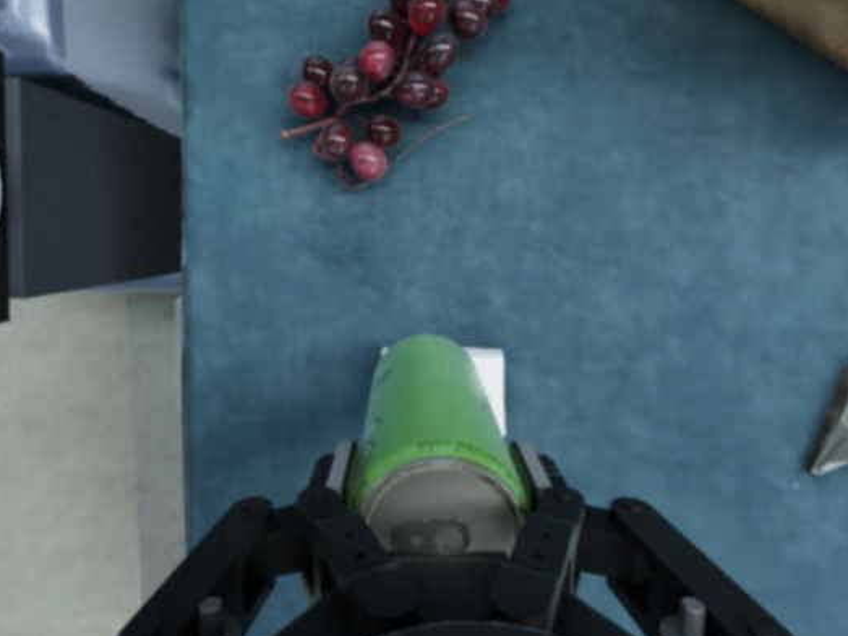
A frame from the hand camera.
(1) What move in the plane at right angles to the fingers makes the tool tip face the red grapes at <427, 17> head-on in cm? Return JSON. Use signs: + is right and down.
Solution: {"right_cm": 0.0, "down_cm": -19.3}
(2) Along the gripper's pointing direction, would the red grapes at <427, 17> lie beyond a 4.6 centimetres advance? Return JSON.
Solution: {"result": true}
